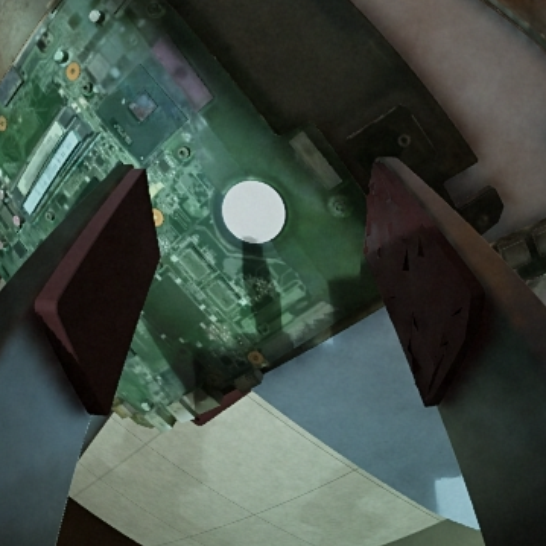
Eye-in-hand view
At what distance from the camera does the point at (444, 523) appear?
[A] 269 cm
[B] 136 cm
[B]

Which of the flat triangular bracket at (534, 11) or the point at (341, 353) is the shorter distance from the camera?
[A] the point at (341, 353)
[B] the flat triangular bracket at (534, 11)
[B]

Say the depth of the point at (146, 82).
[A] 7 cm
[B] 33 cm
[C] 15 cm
[C]

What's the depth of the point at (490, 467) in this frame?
4 cm.

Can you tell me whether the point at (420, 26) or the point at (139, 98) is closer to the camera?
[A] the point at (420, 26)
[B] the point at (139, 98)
[A]

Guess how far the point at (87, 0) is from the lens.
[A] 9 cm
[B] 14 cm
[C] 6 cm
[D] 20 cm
[B]

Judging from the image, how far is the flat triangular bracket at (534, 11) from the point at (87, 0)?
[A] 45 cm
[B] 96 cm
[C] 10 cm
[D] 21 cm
[D]

